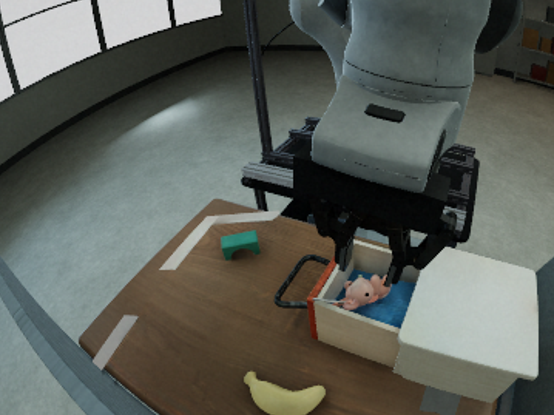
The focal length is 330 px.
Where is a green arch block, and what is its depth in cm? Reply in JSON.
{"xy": [253, 246], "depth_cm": 52.1}
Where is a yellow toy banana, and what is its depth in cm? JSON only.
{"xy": [309, 397], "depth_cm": 32.9}
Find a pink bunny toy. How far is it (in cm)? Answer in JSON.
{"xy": [352, 300], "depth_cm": 36.7}
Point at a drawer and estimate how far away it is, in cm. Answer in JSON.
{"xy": [329, 326], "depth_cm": 37.6}
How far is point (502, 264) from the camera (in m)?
0.365
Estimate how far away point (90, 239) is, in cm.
156.6
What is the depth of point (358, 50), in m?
0.176
